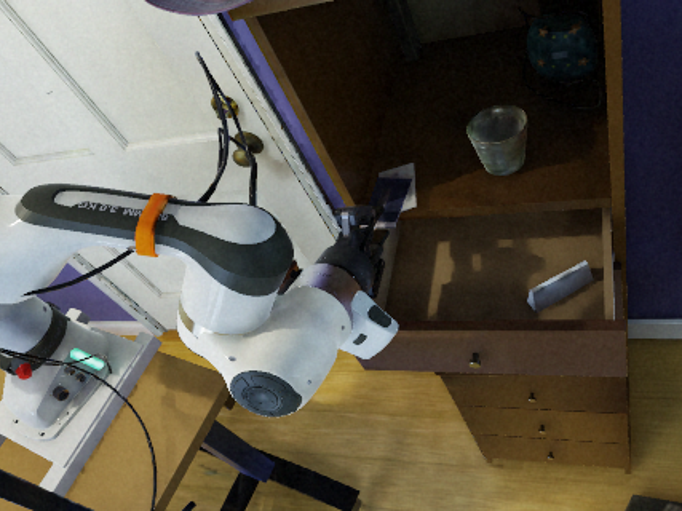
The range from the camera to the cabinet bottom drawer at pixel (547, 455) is 1.56 m.
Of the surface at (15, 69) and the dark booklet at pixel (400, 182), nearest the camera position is the dark booklet at pixel (400, 182).
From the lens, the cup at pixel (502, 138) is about 0.88 m away.
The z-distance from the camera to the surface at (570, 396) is 1.25 m.
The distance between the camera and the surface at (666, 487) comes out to 1.55 m.
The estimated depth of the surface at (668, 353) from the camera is 1.74 m.
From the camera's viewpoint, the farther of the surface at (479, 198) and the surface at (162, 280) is the surface at (162, 280).
